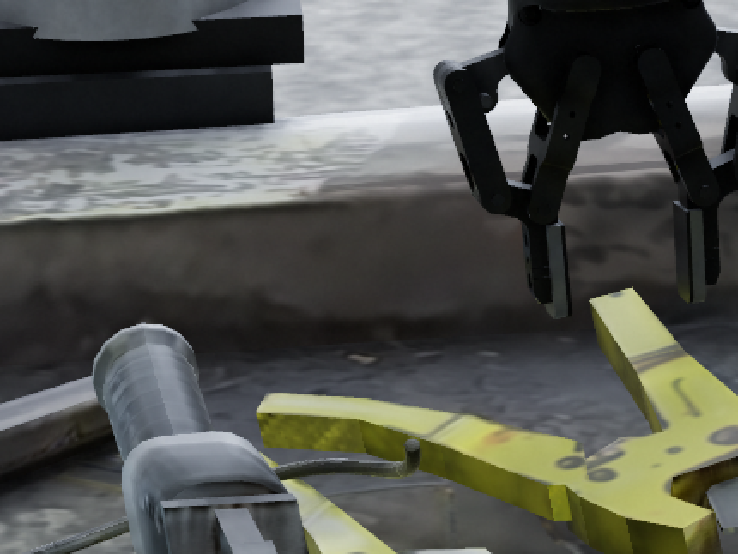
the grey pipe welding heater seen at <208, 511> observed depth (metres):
1.53
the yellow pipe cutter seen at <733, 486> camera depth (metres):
1.69
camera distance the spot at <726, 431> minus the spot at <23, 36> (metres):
-0.34
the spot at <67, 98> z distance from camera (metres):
2.05
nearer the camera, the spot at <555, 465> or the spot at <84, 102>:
spot at <555, 465>
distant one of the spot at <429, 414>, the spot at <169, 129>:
spot at <169, 129>
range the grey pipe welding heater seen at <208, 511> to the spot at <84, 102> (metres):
0.55
